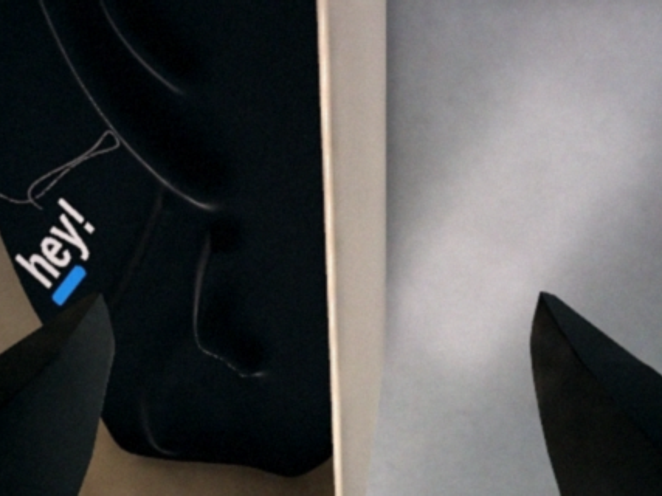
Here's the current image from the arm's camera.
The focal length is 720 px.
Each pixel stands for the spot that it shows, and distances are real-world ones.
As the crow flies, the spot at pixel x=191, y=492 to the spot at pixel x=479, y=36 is 307 millimetres.
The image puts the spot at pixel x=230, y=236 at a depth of 353 millimetres.
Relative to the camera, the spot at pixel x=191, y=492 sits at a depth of 421 millimetres.
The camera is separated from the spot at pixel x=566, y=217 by 422 millimetres.
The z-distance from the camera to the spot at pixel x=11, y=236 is 393 millimetres.
